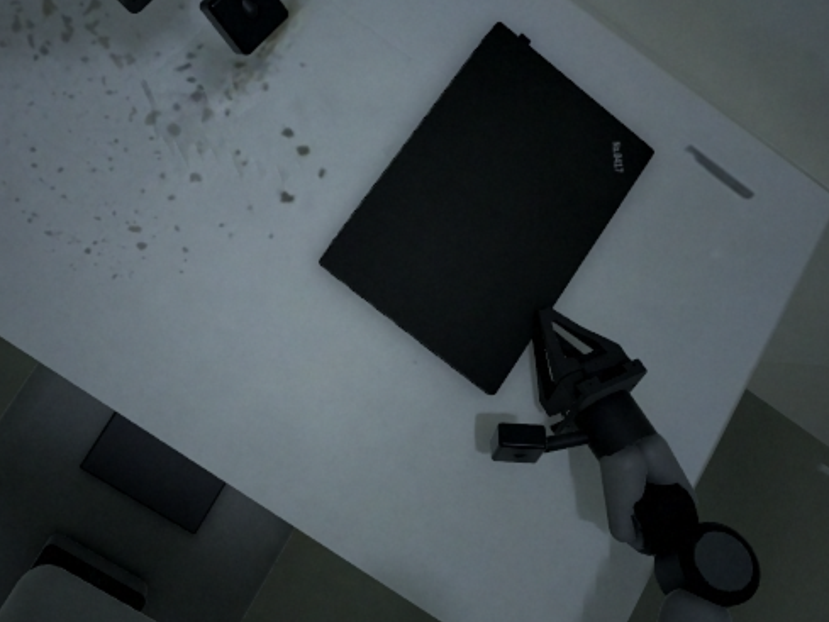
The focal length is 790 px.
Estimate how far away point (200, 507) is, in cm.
117.9
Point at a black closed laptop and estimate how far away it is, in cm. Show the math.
Position in the image: (506, 165)
Endpoints: (406, 140), (578, 268)
Size in pixels = sqrt((578 - 406)**2 + (268 - 140)**2) = 214 px
Physical size ~ 21.2 cm
Distance = focal length * physical size / size in pixels = 790 * 21.2 / 214 = 78.3 cm
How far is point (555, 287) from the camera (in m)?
0.774
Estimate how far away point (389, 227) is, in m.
0.746
